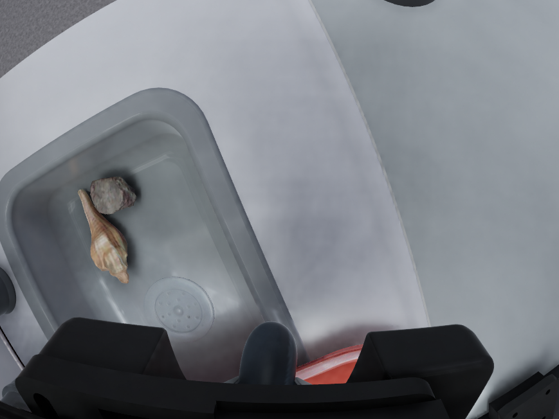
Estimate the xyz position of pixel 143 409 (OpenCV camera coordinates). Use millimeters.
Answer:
(-16, 24, 33)

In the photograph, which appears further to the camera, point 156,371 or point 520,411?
point 520,411

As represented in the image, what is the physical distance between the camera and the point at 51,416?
37 millimetres

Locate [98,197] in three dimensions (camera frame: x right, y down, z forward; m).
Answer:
(-0.136, -0.009, 0.224)

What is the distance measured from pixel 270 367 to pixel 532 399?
0.254 m

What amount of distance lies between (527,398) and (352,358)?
18.2 cm

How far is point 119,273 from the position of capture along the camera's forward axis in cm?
22.9

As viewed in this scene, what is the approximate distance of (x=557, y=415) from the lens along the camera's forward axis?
22.8 cm

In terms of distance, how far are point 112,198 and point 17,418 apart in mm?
216

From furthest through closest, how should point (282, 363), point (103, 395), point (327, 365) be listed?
point (327, 365) > point (282, 363) > point (103, 395)

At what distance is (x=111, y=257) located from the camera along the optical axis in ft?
0.737

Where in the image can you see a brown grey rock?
(105, 196)

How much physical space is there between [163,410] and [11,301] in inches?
9.75

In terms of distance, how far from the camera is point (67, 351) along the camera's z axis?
0.040m

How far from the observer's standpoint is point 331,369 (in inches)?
8.03

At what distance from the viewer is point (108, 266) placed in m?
0.224

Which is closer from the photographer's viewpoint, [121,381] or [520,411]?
[121,381]

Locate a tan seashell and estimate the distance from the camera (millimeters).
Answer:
(106, 249), 225 millimeters

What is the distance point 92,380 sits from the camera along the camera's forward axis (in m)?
0.035
